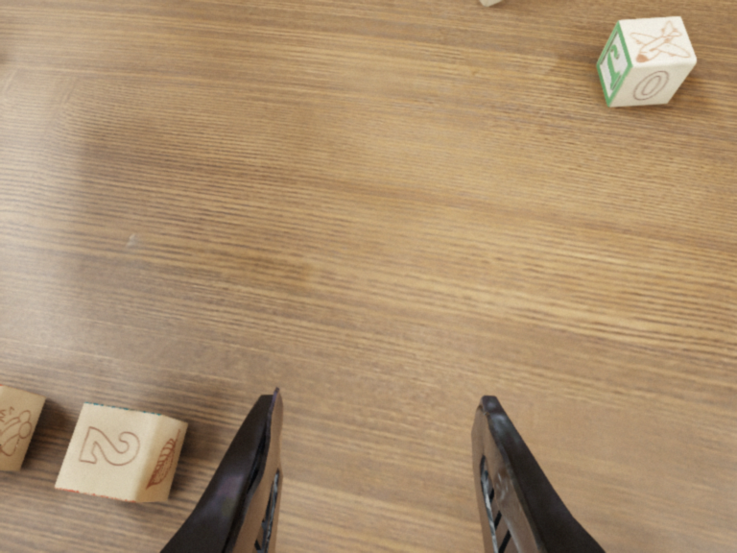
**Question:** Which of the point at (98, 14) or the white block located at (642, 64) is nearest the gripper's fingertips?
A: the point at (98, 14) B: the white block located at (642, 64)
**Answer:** B

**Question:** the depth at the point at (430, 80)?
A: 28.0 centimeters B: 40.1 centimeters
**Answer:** A

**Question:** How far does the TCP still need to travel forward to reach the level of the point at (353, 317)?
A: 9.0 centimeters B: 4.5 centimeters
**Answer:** A

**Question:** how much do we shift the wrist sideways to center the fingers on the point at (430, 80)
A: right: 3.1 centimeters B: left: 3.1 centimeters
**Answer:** A

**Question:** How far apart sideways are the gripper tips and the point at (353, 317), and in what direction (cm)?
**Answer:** Left: 0.9 centimeters

